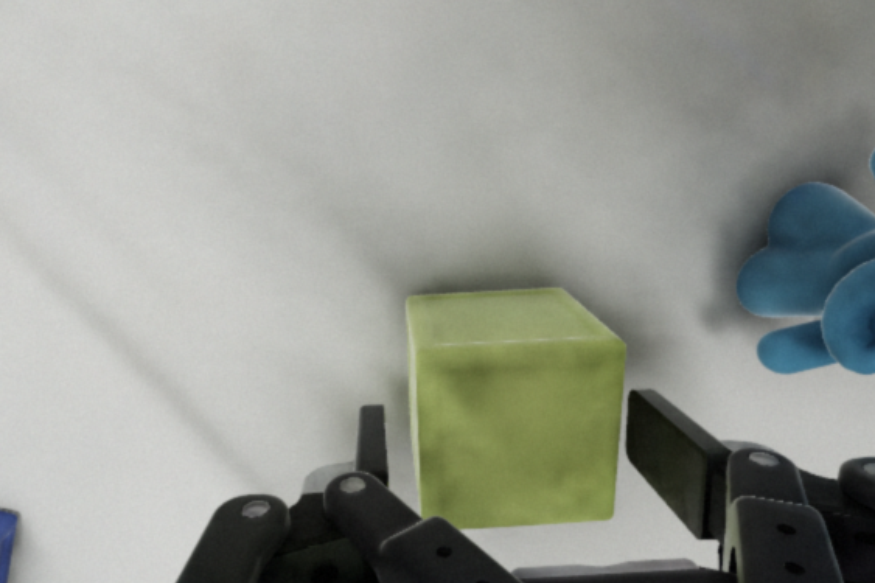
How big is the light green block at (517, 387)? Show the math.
True size ≈ 7.3 cm
Endpoints: (512, 289), (525, 525)
Size in the image = √((525 - 512)² + (525 - 289)²) = 236 px
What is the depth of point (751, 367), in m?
0.205
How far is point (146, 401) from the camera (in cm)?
20.4
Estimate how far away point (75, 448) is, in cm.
20.8
